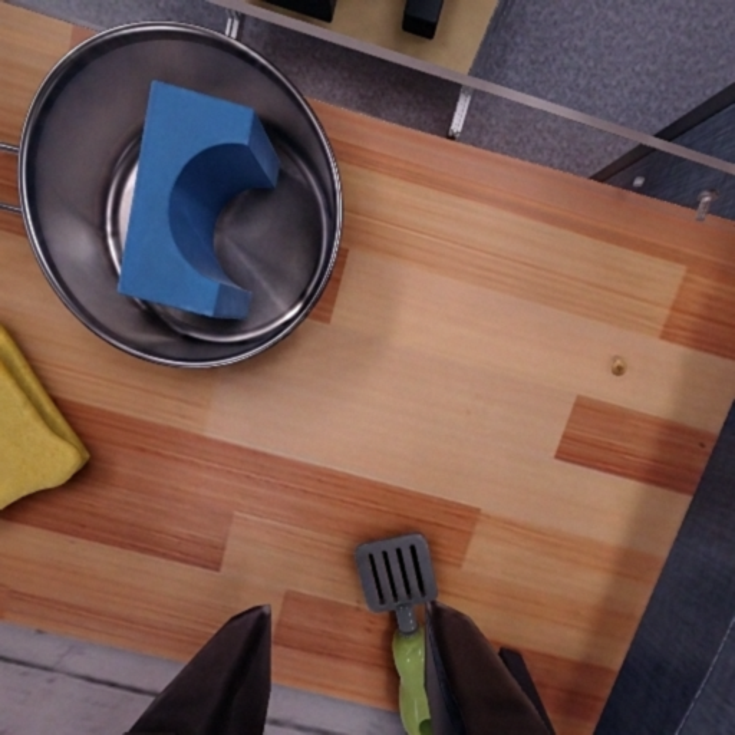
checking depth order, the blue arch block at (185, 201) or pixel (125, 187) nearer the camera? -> The blue arch block at (185, 201).
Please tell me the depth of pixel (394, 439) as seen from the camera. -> 139 mm.
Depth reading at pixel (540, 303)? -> 133 mm.
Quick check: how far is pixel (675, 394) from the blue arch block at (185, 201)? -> 203 mm.
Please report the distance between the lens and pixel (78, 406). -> 136 mm.
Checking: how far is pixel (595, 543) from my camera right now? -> 147 mm.
